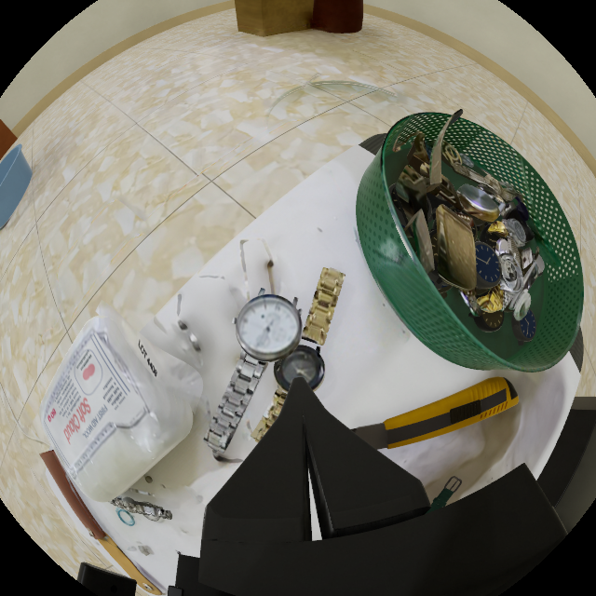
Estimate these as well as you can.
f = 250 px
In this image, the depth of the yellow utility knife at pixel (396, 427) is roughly 5.3 inches.
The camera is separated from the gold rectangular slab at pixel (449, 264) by 5.0 inches.
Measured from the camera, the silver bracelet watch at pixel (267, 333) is 5.5 inches away.
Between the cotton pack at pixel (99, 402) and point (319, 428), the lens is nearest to point (319, 428).
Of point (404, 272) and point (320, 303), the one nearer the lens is point (404, 272).
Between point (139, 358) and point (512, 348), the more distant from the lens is point (512, 348).
